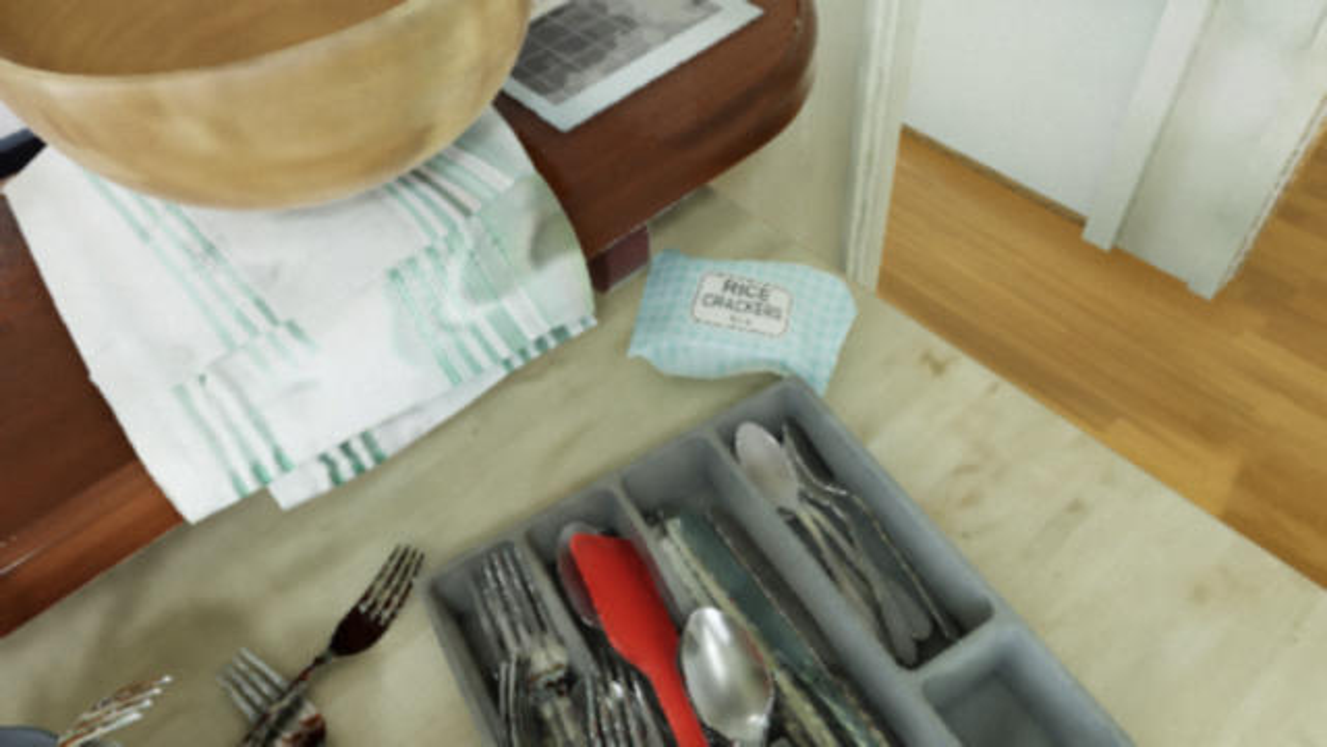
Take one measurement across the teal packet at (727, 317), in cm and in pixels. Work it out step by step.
Real span ≈ 13.6 cm
Endpoints: (641, 305), (845, 335)
Span in pixels = √((845 - 641)² + (335 - 305)²) = 206 px
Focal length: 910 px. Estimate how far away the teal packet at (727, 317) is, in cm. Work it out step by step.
Depth = focal length · real span / span in pixels = 910 · 13.6 / 206 = 60.1 cm
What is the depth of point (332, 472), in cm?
45.9
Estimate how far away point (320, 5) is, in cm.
58.0
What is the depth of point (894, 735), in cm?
45.1
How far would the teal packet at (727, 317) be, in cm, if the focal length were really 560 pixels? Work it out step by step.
Depth = focal length · real span / span in pixels = 560 · 13.6 / 206 = 37.0 cm
